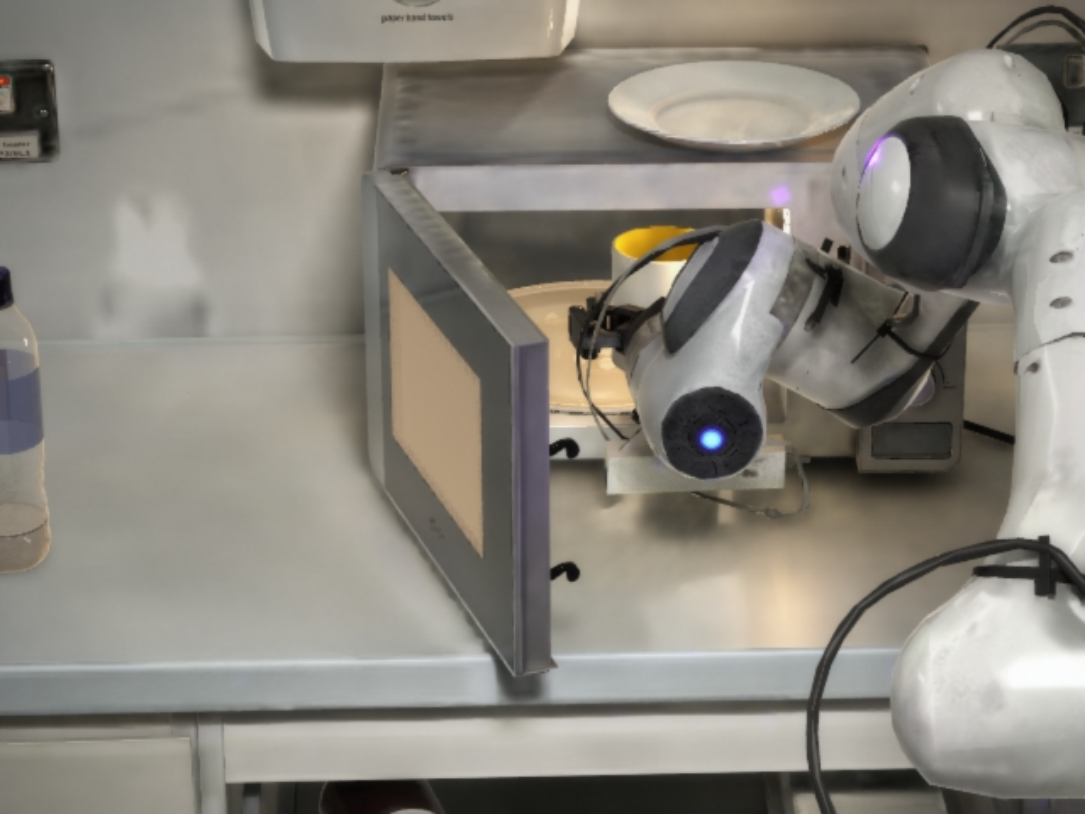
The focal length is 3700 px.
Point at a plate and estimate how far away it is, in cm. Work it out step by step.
Pixel: (780, 100)
Edge pixels: (609, 106), (859, 106)
Size in the image = 859 - 609 = 250 px
Physical size: about 18.8 cm
Distance = focal length * physical size / size in the image = 3700 * 18.8 / 250 = 278.2 cm
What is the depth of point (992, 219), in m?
2.137
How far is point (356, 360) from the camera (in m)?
3.030
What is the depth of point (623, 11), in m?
2.963
